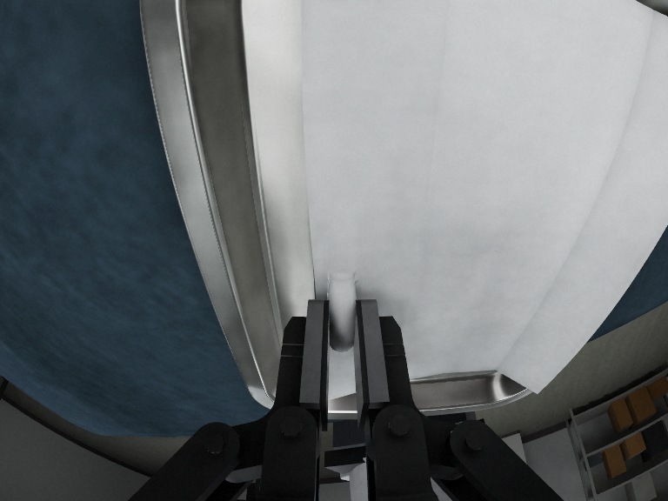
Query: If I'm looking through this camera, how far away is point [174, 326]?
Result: approximately 0.17 m
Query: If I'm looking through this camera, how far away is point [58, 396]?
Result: approximately 0.29 m
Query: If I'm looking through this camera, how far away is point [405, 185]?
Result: approximately 0.10 m
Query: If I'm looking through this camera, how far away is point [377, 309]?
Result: approximately 0.10 m
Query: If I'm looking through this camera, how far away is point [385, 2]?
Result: approximately 0.06 m
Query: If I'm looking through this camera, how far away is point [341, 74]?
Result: approximately 0.07 m
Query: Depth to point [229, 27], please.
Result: approximately 0.07 m
